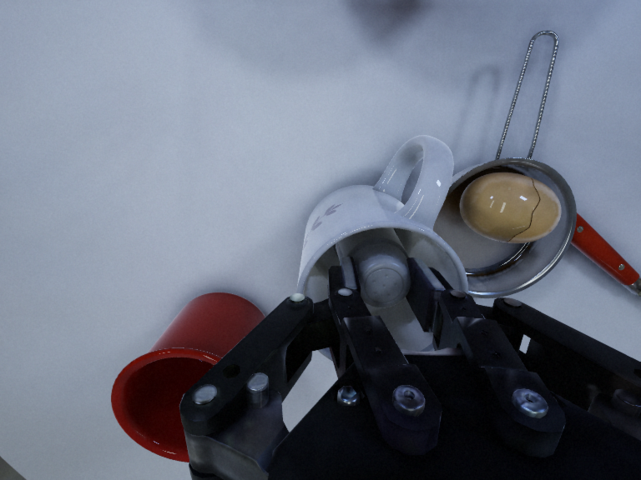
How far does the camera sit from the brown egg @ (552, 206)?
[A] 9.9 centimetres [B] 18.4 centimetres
B
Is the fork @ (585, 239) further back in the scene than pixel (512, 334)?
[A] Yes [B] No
A
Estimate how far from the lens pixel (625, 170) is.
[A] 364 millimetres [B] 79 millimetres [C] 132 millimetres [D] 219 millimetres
D
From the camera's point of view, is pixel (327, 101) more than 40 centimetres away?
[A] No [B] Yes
A
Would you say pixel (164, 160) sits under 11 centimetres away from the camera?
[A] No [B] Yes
A
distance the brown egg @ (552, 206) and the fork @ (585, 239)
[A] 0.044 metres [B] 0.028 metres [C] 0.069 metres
C
